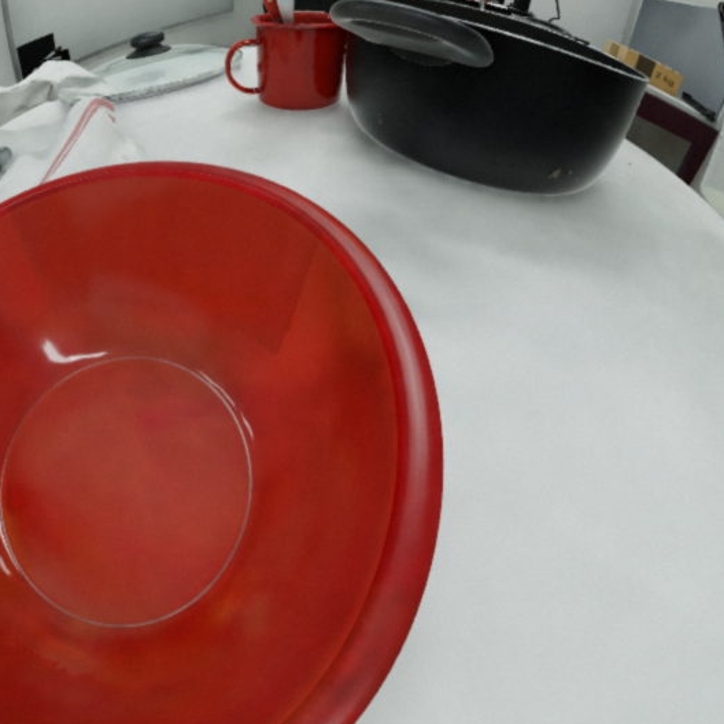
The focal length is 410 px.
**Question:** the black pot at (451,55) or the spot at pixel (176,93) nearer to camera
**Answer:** The black pot at (451,55) is nearer.

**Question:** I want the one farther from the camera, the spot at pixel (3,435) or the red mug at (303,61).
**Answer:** Looks like the red mug at (303,61).

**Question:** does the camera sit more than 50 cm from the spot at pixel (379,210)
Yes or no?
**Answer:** No.

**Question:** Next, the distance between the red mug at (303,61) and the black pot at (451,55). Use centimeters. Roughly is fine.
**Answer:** The distance is about 17 cm.

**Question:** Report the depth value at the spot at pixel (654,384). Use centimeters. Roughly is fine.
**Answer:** It's roughly 16 cm from the lens.

